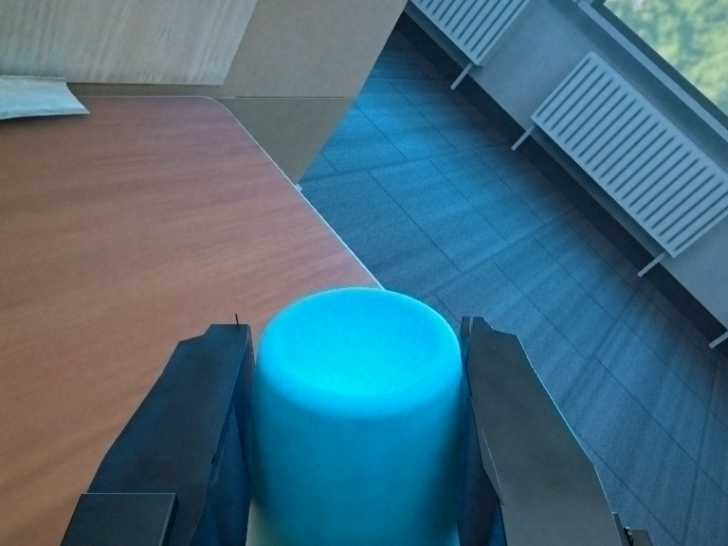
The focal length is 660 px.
1. how far forward must the claw go to be level with the whitish flat strip seen at (22, 92)
(in centimeters) No need to be exact. Spell it out.
eighteen centimetres
2. In this picture, the whitish flat strip seen at (22, 92) is left of the gripper or right?
left
